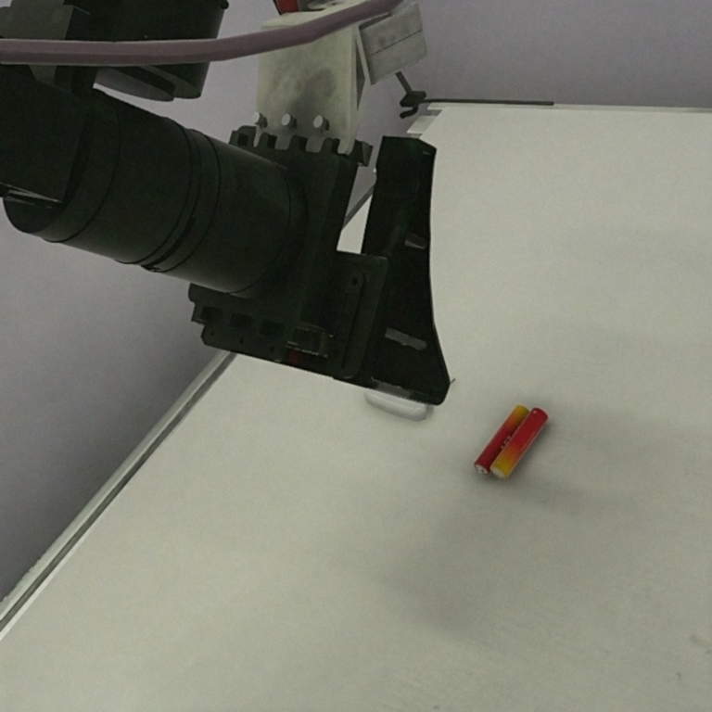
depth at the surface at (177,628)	681 millimetres
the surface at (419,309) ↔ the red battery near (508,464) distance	144 millimetres
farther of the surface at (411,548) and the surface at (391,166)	The surface at (411,548)
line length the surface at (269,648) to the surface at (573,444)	191 millimetres
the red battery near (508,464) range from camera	647 millimetres
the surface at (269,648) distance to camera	641 millimetres
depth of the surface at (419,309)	537 millimetres
